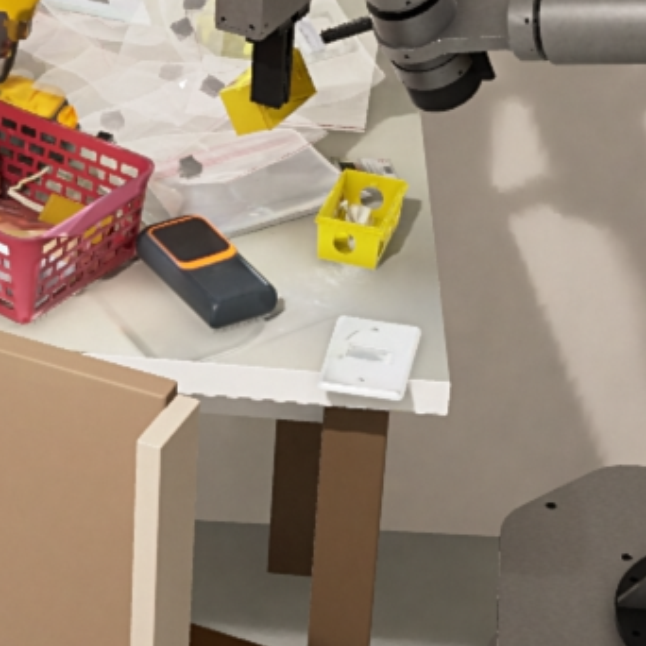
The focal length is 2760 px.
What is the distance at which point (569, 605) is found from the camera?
2.746 metres

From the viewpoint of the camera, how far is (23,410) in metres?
1.845

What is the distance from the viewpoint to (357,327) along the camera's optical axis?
232.0cm

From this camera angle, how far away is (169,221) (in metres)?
2.399

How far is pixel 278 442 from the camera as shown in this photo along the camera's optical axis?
317.8 cm

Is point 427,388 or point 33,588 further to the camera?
point 427,388

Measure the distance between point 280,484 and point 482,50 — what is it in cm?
124.5

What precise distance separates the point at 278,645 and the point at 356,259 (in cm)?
86.5

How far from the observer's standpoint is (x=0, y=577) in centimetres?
192.6

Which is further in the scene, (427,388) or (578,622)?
(578,622)

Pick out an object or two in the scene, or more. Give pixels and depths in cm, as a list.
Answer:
- red basket (27, 267): 226.3 cm

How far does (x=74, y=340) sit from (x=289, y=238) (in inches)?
10.13

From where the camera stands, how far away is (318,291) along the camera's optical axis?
2.378 meters

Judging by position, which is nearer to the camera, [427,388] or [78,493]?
[78,493]

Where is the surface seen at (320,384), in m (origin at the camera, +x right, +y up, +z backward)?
(-0.002, -0.050, -2.247)

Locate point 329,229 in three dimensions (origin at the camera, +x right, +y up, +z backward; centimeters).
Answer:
(0.6, 8.1, -240.3)

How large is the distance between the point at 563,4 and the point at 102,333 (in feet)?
1.746

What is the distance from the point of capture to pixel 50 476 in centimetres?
186.4
